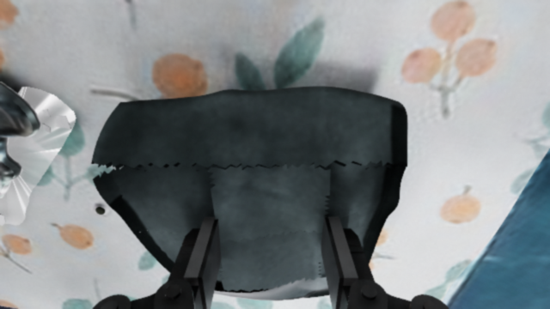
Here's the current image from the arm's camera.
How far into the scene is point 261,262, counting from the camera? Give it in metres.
0.146 metres

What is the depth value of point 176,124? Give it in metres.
0.131 metres

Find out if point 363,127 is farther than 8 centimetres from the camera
yes

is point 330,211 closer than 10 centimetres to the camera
no

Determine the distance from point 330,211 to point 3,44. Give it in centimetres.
19.2 centimetres

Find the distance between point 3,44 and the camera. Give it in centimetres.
15.9 centimetres

